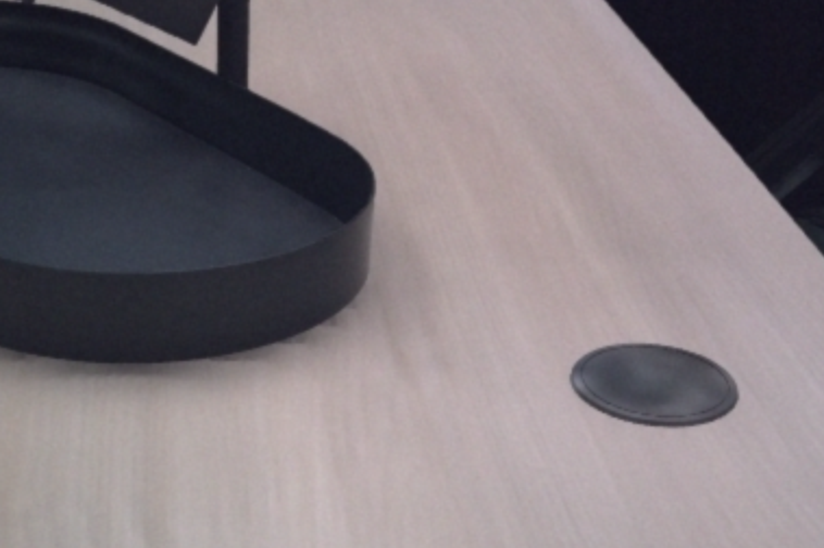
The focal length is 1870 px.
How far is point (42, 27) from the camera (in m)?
0.797
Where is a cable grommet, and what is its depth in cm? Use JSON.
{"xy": [614, 390], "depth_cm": 56.3}
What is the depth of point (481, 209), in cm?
69.4
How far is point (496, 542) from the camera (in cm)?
48.6
